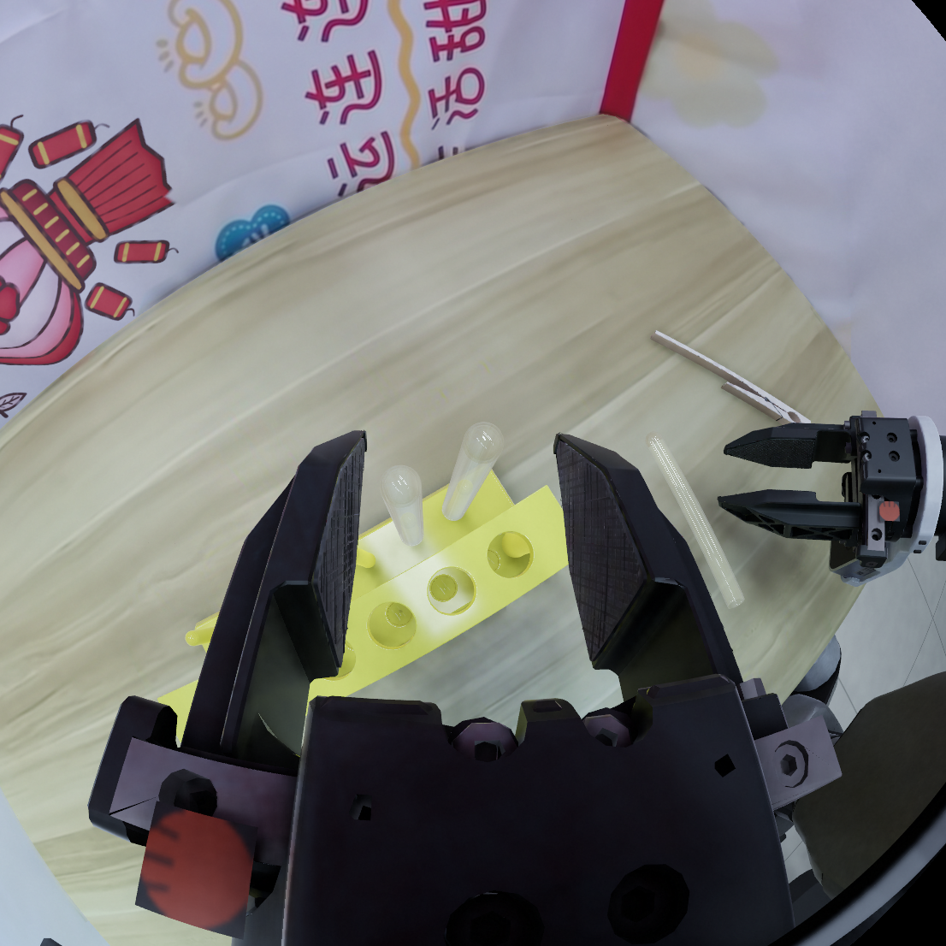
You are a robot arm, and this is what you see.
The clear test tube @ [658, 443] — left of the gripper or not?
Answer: No
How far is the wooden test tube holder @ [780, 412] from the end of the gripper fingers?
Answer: 370 millimetres
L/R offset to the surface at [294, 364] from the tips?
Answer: 111 millimetres to the left
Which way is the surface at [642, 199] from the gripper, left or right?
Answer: Right
